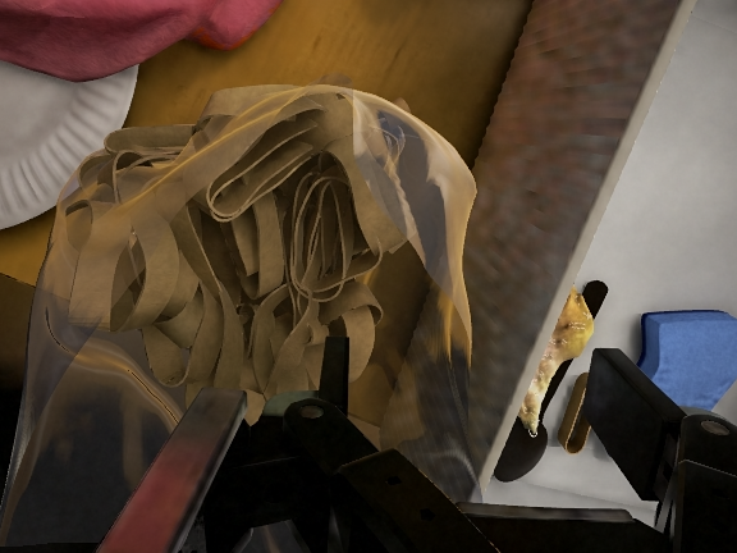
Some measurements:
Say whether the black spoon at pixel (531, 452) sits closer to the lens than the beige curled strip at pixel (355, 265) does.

no

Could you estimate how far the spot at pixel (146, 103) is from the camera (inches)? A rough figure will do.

12

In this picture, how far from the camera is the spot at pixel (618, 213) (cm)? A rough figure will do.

36

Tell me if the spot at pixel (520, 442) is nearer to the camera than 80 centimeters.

yes

